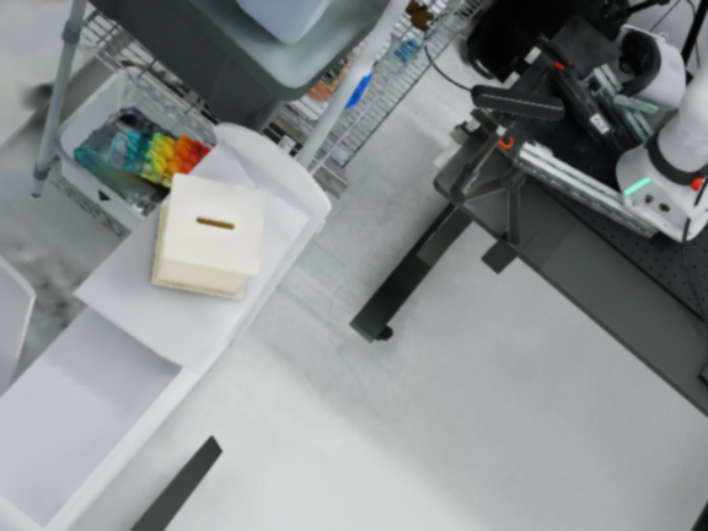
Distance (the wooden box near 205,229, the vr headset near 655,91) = 1.05 m.
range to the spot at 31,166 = 3.16 m.
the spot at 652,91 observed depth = 2.67 m.
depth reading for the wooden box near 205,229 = 2.18 m.
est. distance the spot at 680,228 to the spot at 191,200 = 1.04 m.
